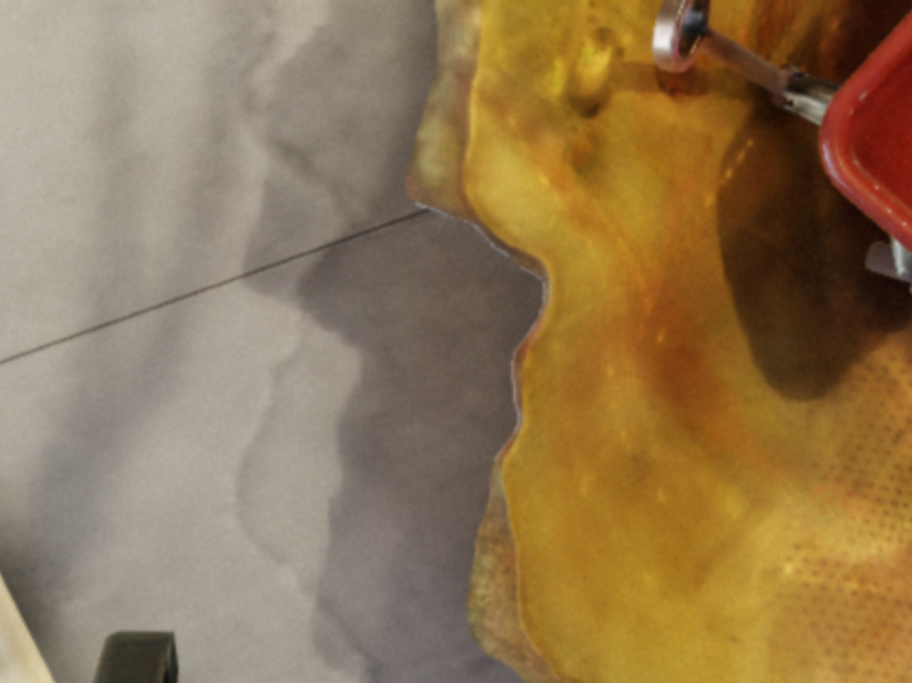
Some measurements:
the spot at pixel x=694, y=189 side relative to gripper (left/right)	right
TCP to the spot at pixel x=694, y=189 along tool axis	9.4 centimetres
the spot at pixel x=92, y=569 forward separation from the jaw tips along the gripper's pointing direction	10.8 centimetres
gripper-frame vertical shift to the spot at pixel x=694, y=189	up by 3.6 centimetres
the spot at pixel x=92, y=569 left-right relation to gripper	left
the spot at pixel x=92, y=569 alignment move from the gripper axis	left by 6.6 centimetres, then down by 3.4 centimetres
